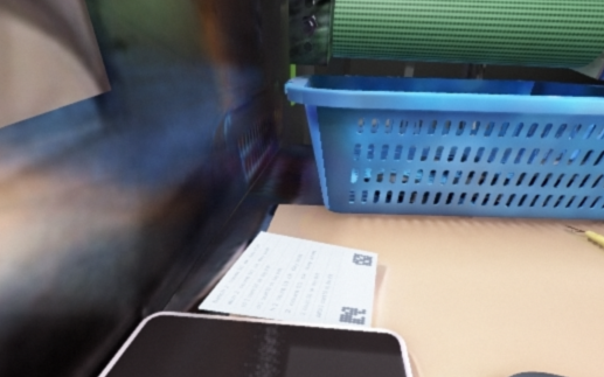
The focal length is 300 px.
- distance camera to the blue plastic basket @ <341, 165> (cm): 25.7
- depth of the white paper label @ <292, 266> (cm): 21.1
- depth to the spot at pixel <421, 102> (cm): 20.8
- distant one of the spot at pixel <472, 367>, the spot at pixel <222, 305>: spot at pixel <222, 305>
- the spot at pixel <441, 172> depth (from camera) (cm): 25.4
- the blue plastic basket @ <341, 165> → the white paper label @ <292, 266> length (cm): 9.8
